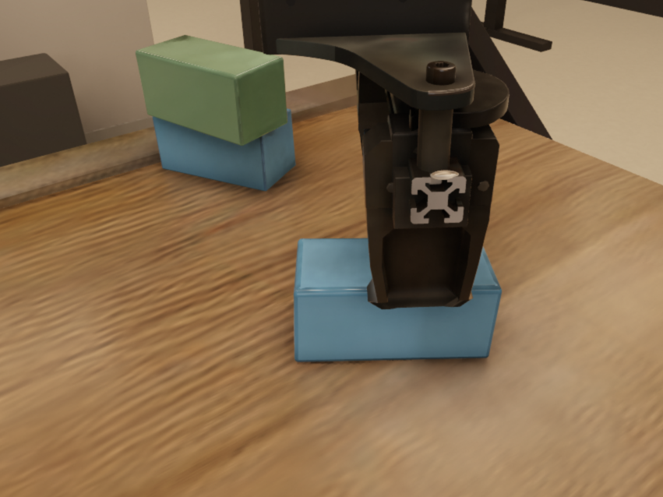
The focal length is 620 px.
Question: Find the distance between the green rectangular block at column 245, row 84 and the camera.
A) 25 centimetres
B) 13 centimetres
Answer: A) 25 centimetres

Question: What is the distance between the camera and the point at column 593, row 311?
A) 42 centimetres
B) 22 centimetres
Answer: B) 22 centimetres

Question: Depth estimate for the point at column 334, row 314, please.
A) 12 centimetres
B) 19 centimetres
C) 29 centimetres
Answer: B) 19 centimetres

Question: In this picture, how far from the camera is the point at column 153, row 75?
A) 19 centimetres
B) 27 centimetres
Answer: B) 27 centimetres

Question: Distance of the point at column 147, row 65 from camera < 40 centimetres?
A) Yes
B) No
Answer: A) Yes

Question: The point at column 91, row 350 — depth?
A) 43 centimetres
B) 20 centimetres
Answer: B) 20 centimetres

Question: Which of these two is further from the camera: the point at column 319, row 118, the point at column 4, row 389?
A) the point at column 4, row 389
B) the point at column 319, row 118
Answer: B) the point at column 319, row 118

